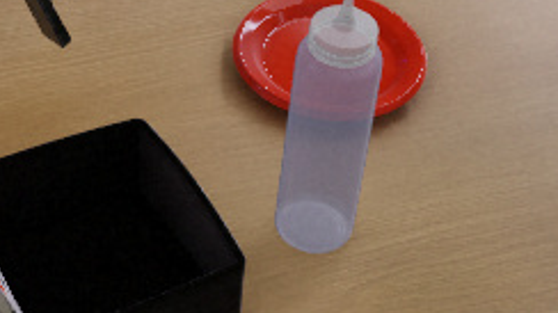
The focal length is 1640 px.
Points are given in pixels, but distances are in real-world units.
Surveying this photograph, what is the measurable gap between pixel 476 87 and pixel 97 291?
330mm

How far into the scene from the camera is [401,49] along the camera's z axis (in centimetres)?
117.3

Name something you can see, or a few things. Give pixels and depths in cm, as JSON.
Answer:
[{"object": "translucent squeeze bottle", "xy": [335, 106], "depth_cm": 94.4}]

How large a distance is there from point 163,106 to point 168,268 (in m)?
0.149

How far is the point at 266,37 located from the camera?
1173mm

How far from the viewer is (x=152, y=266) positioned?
101.2 centimetres

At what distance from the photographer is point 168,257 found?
1019mm

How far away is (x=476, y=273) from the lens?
104.1cm

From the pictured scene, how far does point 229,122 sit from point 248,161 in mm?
38

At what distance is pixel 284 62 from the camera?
3.801ft

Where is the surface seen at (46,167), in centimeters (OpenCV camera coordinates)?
(-14.2, 0.7, 99.9)

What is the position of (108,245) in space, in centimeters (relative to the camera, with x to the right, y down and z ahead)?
(-10.6, 5.6, 102.0)

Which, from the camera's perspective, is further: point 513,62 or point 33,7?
point 513,62

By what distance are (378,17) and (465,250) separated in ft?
0.712

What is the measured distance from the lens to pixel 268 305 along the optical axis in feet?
3.296

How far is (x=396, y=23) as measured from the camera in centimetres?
118.6
